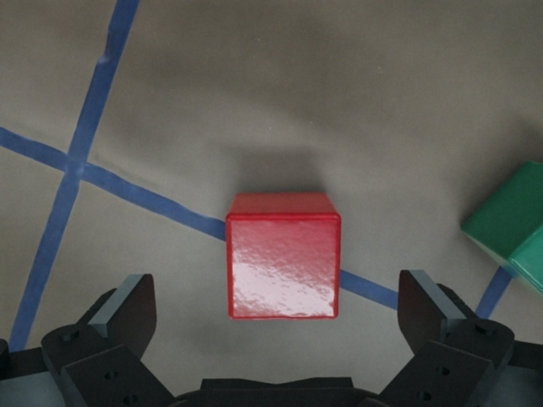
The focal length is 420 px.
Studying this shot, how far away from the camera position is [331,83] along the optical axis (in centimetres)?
21.4

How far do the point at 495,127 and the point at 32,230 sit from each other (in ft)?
0.825

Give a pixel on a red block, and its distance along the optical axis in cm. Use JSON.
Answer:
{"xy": [263, 246], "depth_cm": 18.0}

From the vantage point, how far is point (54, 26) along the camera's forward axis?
208 millimetres

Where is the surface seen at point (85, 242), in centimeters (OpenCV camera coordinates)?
(-10.2, 2.1, 23.2)

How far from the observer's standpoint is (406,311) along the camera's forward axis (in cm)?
14.0

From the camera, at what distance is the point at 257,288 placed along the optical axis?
0.184 meters

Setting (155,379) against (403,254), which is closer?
(155,379)

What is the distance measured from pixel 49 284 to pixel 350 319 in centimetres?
17.0

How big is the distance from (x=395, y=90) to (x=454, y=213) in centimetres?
7.4

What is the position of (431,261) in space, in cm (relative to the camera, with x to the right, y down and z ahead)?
(8.8, 3.2, 23.4)

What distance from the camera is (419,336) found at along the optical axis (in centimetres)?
12.7

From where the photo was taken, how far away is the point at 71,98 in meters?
0.216

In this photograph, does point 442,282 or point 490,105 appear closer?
point 490,105

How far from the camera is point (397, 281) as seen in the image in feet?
0.777

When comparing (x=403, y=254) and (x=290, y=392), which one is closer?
(x=290, y=392)

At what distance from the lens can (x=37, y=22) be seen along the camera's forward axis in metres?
0.208

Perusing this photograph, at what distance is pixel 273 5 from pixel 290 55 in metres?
0.025
